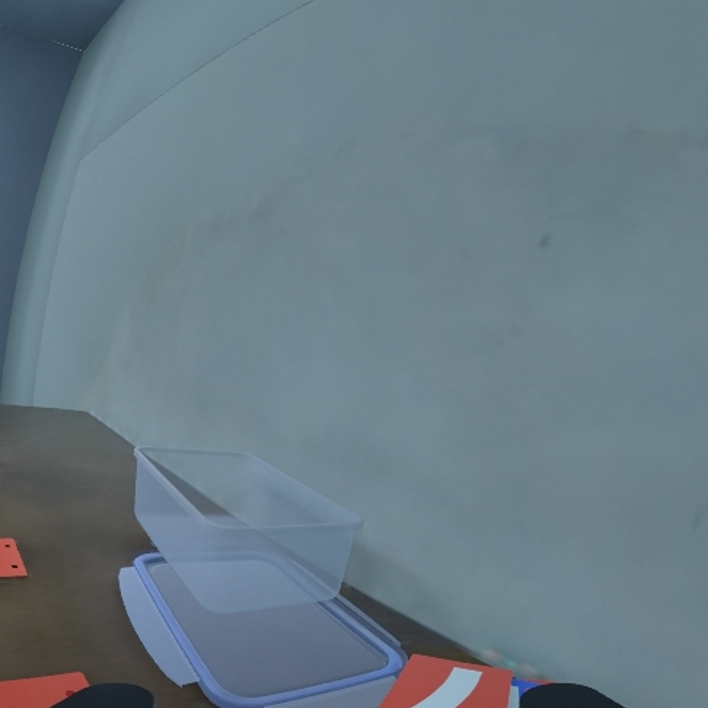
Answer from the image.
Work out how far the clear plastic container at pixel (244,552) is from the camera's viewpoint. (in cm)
36

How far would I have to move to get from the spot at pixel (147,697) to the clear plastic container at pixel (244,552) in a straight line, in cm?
24

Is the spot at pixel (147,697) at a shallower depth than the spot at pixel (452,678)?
yes

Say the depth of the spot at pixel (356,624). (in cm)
39

